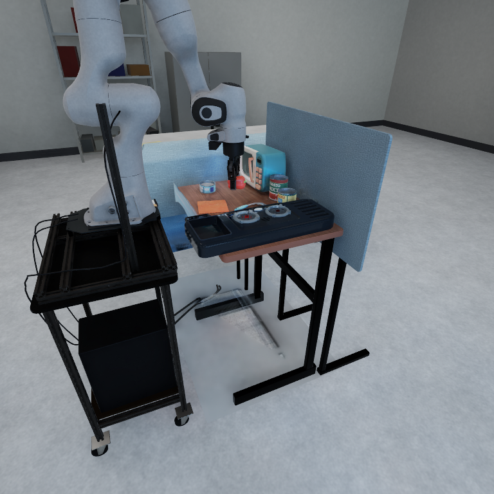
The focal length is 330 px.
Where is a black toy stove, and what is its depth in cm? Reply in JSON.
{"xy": [242, 236], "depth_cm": 92.1}
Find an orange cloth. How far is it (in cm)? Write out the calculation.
Location: (221, 208)
Endpoints: (198, 207), (226, 205)
Size in the image = sqrt((226 - 198)**2 + (207 - 205)**2) = 28 px
Physical size ~ 10.5 cm
Distance = focal length * physical size / size in the image = 330 * 10.5 / 28 = 123.8 cm
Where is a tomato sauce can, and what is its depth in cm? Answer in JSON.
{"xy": [274, 182], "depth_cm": 120.5}
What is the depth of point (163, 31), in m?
0.904
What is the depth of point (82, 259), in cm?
96.1
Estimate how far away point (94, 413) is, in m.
1.051
